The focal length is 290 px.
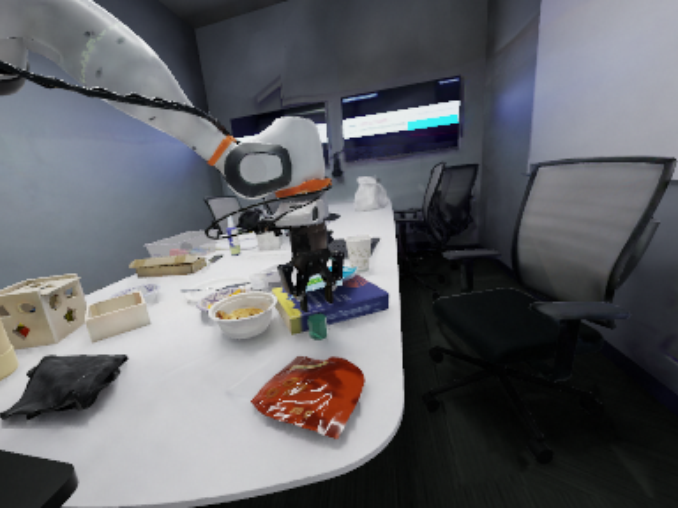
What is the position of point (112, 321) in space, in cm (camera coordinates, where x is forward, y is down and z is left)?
(62.7, 16.7, 56.5)

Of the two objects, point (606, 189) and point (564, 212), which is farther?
point (564, 212)

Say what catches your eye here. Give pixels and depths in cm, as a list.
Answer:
- black towel (53,383): 41.6 cm
- red snack bag (301,381): 41.9 cm
- chair (558,217): 133.5 cm
- wooden open box (122,314): 64.0 cm
- wooden shape sorter cube (20,297): 56.4 cm

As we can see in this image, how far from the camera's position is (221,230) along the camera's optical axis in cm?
200.7

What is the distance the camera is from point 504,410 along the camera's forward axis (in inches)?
55.03

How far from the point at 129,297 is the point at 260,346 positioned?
48.0 cm

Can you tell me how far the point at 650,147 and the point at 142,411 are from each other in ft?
6.447

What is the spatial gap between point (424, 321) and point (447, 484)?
3.848ft

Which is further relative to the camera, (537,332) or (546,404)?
(546,404)

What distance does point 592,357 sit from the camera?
175.2 centimetres

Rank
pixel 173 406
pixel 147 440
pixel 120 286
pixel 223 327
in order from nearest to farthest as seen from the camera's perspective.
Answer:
1. pixel 147 440
2. pixel 173 406
3. pixel 223 327
4. pixel 120 286

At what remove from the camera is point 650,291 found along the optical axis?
57.86 inches

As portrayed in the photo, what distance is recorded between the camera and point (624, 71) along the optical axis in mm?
1515

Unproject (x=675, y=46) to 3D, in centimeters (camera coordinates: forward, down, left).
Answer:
(127.9, -76.7, -120.5)

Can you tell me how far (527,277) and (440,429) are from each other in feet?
2.589

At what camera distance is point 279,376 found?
1.518 ft

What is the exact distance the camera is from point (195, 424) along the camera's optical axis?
0.385 m

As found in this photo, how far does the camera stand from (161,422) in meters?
0.387
